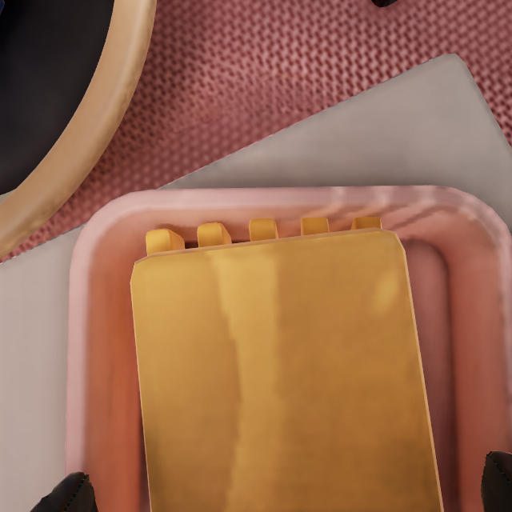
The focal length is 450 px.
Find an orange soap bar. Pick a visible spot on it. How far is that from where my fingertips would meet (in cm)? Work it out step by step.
Where the fingertips would meet: at (286, 483), depth ≈ 9.4 cm
Orange soap bar: at (310, 359), depth ≈ 10.1 cm
Forward = object depth − fingertip depth = 10.1 − 9.4 = 0.7 cm
Right of the fingertips ≈ 0.6 cm
Down from the fingertips ≈ -2.4 cm
Distance = √(forward² + right² + down²) = √(0.7² + 0.6² + (-2.4)²) = 2.6 cm
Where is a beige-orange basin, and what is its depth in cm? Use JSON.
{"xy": [62, 163], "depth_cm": 22.7}
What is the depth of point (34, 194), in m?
0.23
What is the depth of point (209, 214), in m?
0.11
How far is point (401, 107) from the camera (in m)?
0.14
